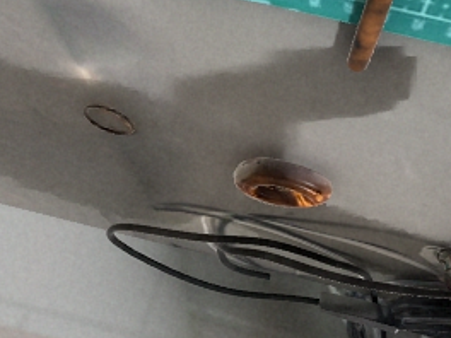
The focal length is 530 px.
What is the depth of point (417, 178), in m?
0.226
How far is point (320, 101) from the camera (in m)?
0.194
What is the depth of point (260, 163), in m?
0.232
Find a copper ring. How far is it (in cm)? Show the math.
Position in the image: (299, 183)
Opposite edges: (234, 171), (331, 196)
Apparent size = √((331 - 234)² + (196 - 171)²) = 100 px
Physical size ≈ 4.5 cm
Distance = focal length × physical size / apparent size = 530 × 4.5 / 100 = 23.9 cm
